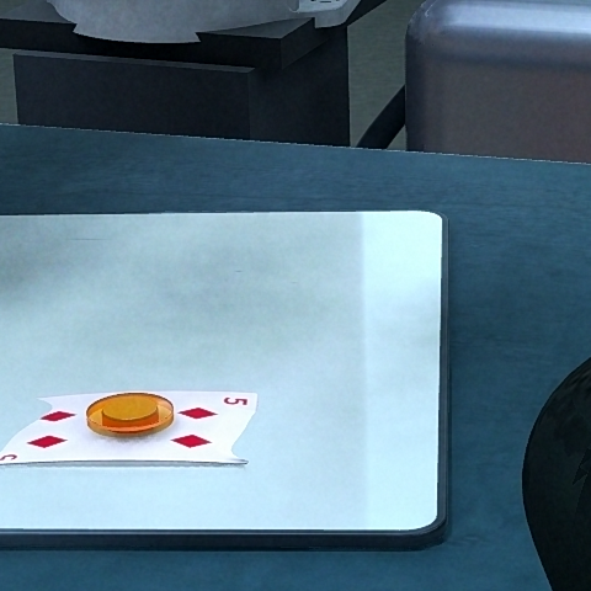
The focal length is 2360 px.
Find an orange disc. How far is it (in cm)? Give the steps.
Location: (148, 414)
Opposite edges: (86, 415), (173, 415)
Span in pixels = 173 − 86 = 87 px
Actual span ≈ 2.9 cm
Depth = focal length × actual span ÷ span in pixels = 2360 × 2.9 ÷ 87 = 78.7 cm
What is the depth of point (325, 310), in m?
0.883
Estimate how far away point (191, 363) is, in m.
0.840
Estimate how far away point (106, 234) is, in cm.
97.6
